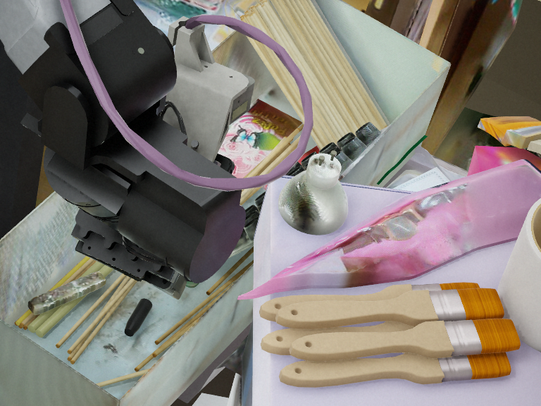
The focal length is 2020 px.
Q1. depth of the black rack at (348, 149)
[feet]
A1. Approximately 5.0 ft.

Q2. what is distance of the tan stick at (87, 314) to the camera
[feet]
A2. Looks like 4.9 ft.

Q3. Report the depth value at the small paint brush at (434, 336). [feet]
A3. 4.2 ft from the camera.

